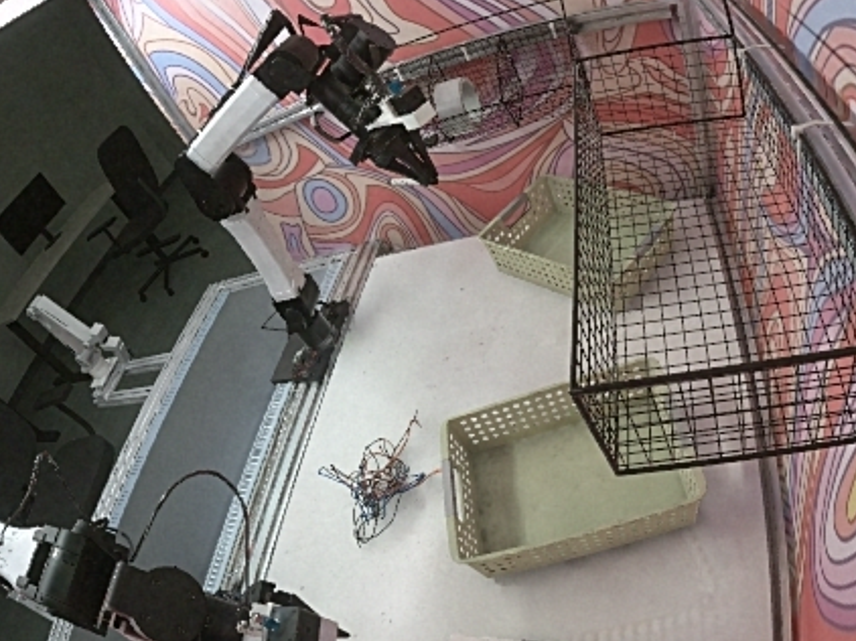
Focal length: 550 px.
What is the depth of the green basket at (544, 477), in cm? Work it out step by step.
Physical size ≈ 21.6 cm
Opposite edges: (542, 387), (587, 553)
Size in pixels = √((587 − 542)² + (553 − 387)²) = 172 px
Distance from the camera = focal length × physical size / size in pixels = 550 × 21.6 / 172 = 69.1 cm
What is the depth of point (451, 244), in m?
1.11
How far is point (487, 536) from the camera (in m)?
0.69
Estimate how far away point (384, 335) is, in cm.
101.3
